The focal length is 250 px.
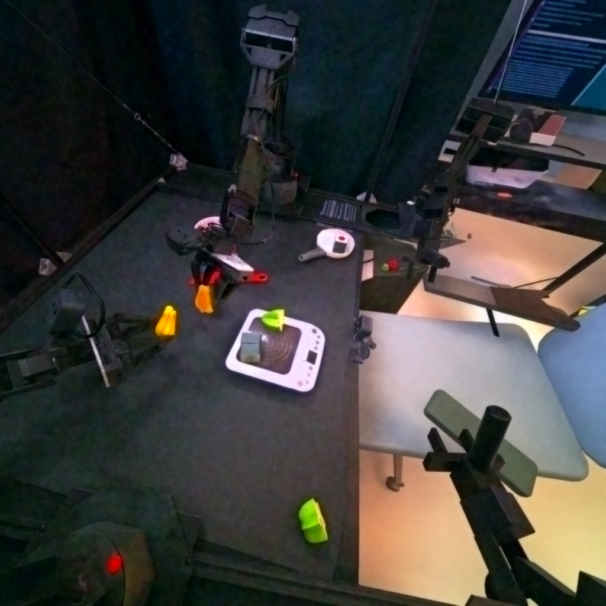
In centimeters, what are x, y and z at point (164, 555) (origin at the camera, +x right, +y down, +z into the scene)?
(-17.6, 32.0, 31.8)

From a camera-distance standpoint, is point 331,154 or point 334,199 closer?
point 331,154

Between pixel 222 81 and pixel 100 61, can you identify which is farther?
pixel 222 81

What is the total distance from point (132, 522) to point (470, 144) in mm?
890

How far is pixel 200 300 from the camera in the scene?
527 millimetres

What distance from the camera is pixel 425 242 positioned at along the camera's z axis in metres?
0.520

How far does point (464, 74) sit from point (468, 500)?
1049 mm

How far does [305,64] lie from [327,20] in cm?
13.5

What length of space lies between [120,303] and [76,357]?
246 millimetres

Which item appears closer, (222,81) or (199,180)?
(222,81)

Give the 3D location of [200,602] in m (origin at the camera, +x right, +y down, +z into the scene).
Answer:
(-0.134, 0.389, 0.326)

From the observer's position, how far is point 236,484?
40.3 cm

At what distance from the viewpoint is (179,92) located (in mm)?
811

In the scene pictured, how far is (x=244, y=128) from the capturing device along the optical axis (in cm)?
45.8

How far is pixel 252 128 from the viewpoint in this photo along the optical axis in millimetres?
455

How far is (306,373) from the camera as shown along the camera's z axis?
0.502m

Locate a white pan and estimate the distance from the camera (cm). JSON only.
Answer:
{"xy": [325, 238], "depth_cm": 80.9}

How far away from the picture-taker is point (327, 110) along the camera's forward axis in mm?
805
